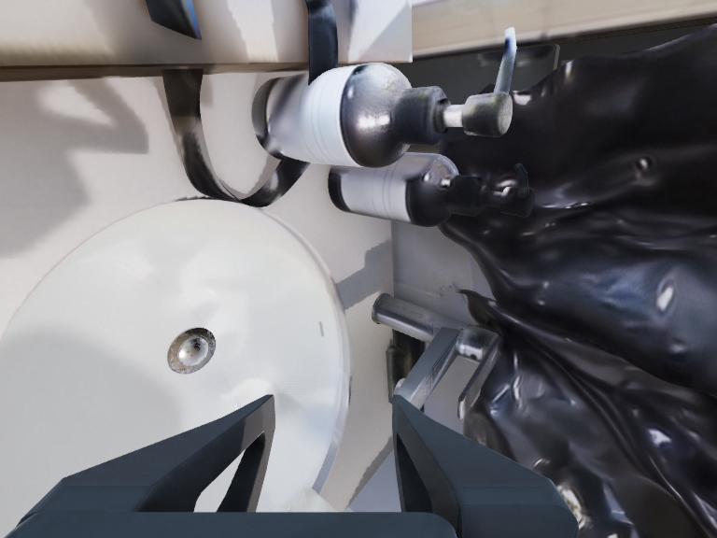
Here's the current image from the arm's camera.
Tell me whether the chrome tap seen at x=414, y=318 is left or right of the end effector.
Right.
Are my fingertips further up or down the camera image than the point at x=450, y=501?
Up.
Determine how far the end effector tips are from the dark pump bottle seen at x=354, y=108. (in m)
0.156 m.
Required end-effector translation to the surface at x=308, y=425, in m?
Left by 0.060 m, down by 0.240 m and forward by 0.304 m.
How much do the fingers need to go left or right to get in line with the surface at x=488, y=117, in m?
Right by 0.073 m.
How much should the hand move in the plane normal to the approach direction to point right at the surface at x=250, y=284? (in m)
Left by 0.123 m and down by 0.033 m.
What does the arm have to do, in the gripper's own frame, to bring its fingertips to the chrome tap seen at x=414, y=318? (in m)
Right by 0.075 m, down by 0.068 m and forward by 0.267 m.
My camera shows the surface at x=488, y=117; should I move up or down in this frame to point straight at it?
Up.
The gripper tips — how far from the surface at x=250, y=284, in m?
0.319 m.
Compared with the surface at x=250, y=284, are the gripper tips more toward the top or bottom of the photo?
Bottom.
